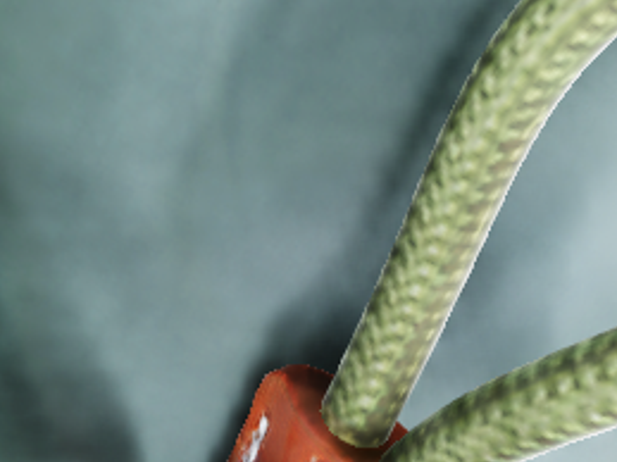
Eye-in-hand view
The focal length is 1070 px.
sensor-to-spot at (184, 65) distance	0.085 m
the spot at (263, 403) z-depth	0.107 m
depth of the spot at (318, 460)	0.100 m
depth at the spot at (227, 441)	0.117 m
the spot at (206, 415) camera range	0.114 m
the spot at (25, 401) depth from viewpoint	0.108 m
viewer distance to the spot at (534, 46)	0.078 m
